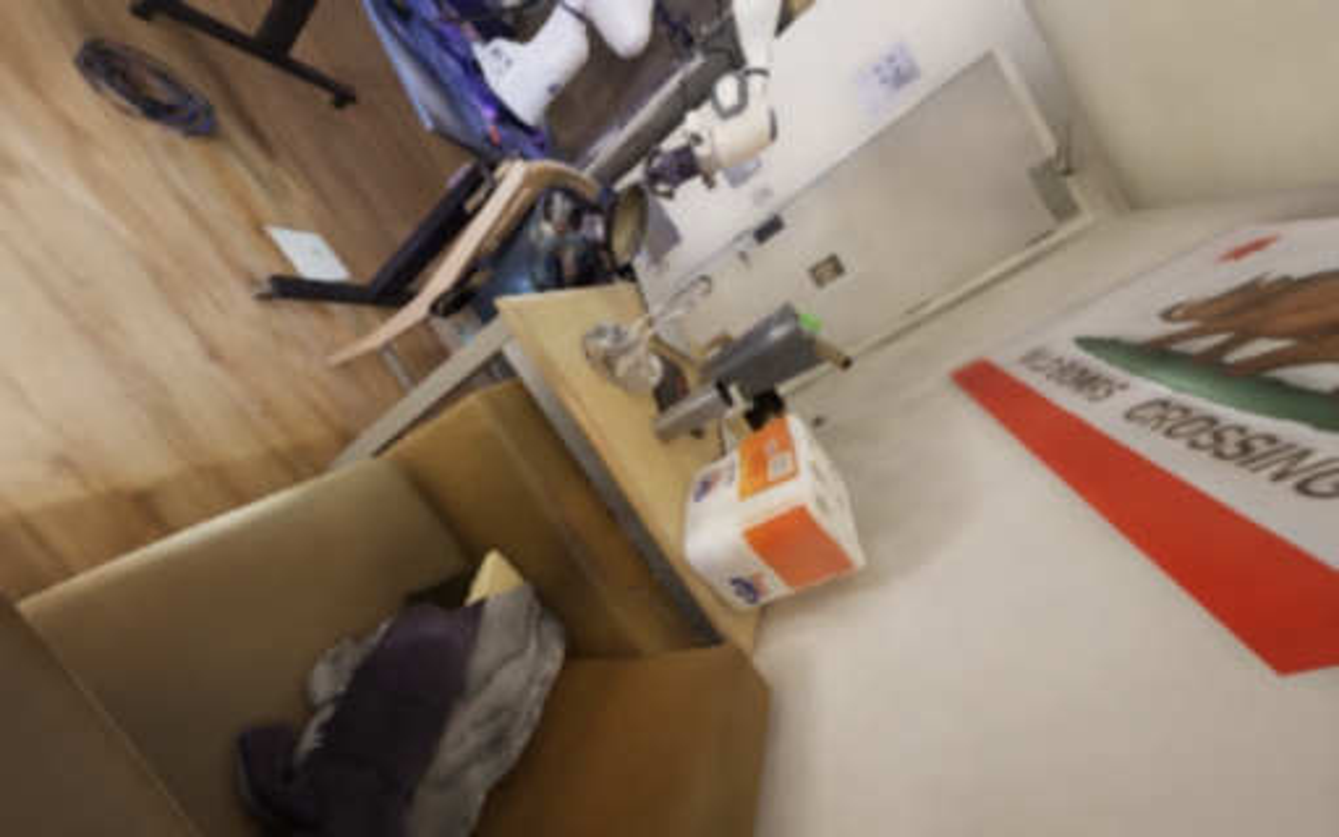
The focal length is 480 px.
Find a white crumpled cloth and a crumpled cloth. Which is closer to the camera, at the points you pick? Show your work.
White crumpled cloth: at (644, 364), depth: about 112.3 cm
Crumpled cloth: at (524, 663), depth: about 80.7 cm
Compare the depths: 80.7 < 112.3
Closer to the camera: crumpled cloth
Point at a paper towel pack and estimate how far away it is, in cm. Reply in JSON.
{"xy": [783, 516], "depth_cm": 88.4}
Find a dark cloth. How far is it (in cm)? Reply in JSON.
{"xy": [354, 757], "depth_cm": 57.0}
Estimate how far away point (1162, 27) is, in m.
1.63
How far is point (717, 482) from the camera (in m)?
1.09
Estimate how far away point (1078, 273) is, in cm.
197.4
